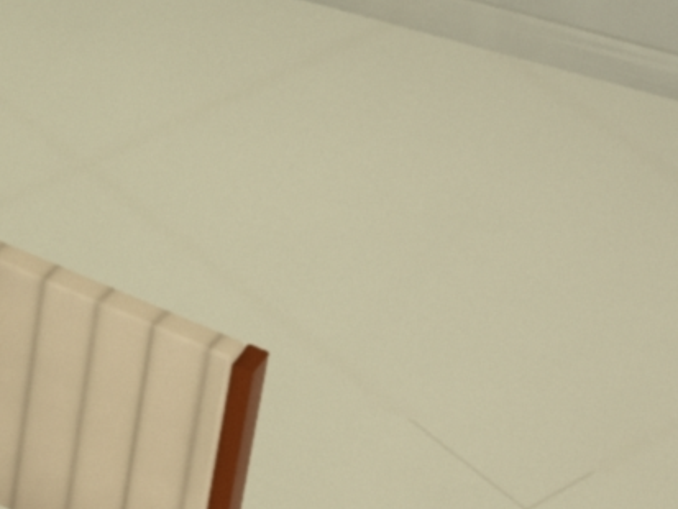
* **the spot at column 248, row 375 observed depth:** 4.21 meters
* **the spot at column 184, row 452 to the spot at column 248, row 375 straight line:** 0.14 meters
* **the spot at column 135, row 301 → the spot at column 4, row 429 length:** 0.24 meters
* **distance from camera to the spot at column 4, row 429:** 4.39 meters
* **distance camera to the spot at column 35, row 435:** 4.37 meters
* **the spot at column 184, row 452 depth (from camera):** 4.29 meters
* **depth of the spot at column 243, row 475:** 4.32 meters
* **camera range to the spot at column 54, row 421:** 4.35 meters
